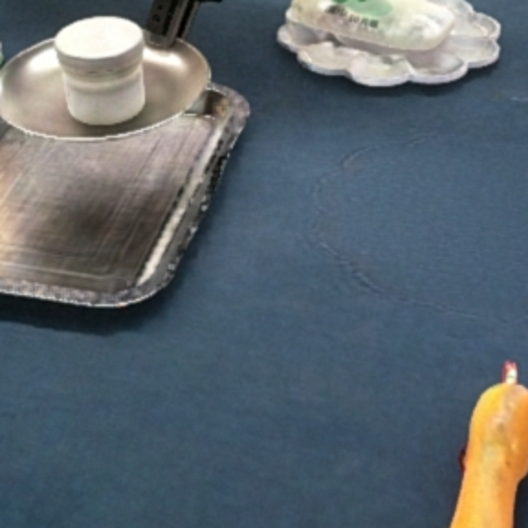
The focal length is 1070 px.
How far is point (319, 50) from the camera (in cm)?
83.1
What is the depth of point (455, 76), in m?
0.785
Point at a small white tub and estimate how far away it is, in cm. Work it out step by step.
Position in the image: (109, 107)
Edges: (66, 95), (142, 87)
Size in the image = sqrt((142 - 66)^2 + (95 - 87)^2) = 76 px
Actual size: about 4.7 cm
Distance = focal length * actual size / size in the image = 1070 * 4.7 / 76 = 66.2 cm
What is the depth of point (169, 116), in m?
0.658
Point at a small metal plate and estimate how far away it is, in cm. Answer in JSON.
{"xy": [30, 105], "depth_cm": 68.2}
